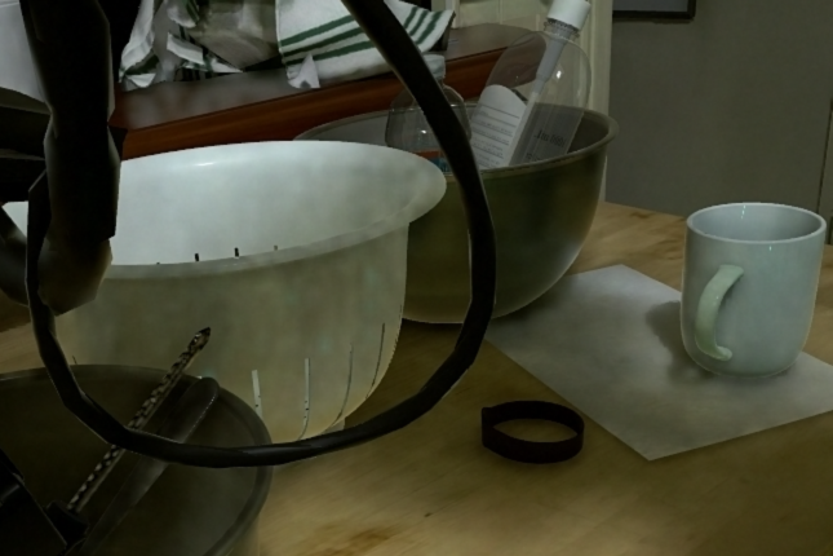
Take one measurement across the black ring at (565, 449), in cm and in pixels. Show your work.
Actual size ≈ 5.9 cm
Edges: (481, 432), (583, 432)
Size in the image = 583 - 481 = 102 px
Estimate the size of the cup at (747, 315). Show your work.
Actual size ≈ 12.1 cm
Edges: (741, 377), (758, 203)
Size in the image = √((758 - 741)² + (377 - 203)²) = 175 px
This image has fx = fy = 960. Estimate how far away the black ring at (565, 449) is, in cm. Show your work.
Distance = focal length · actual size / size in the image = 960 · 5.9 / 102 = 55.5 cm
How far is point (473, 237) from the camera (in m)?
0.198
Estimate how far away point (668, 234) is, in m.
0.906
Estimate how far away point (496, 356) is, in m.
0.698
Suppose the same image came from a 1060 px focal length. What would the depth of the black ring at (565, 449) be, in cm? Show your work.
Distance = focal length · actual size / size in the image = 1060 · 5.9 / 102 = 61.3 cm
